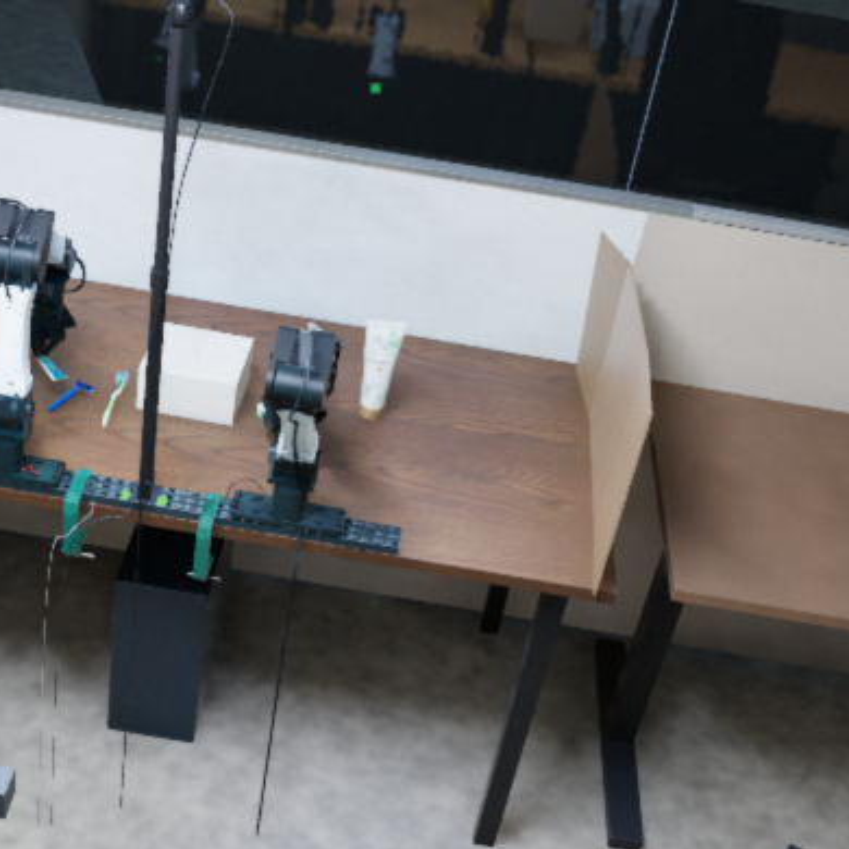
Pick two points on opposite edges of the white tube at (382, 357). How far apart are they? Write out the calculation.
Physical size ≈ 17.9 cm
Opposite edges: (377, 409), (387, 322)
Size in pixels = √((387 - 377)² + (409 - 322)²) = 88 px
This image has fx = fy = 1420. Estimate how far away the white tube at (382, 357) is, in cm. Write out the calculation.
Distance from the camera = focal length × physical size / size in pixels = 1420 × 17.9 / 88 = 288.8 cm
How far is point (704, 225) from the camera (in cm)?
292.2
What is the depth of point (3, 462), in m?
2.452
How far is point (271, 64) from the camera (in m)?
2.849
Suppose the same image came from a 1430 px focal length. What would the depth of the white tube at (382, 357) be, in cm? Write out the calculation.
Distance from the camera = focal length × physical size / size in pixels = 1430 × 17.9 / 88 = 290.9 cm
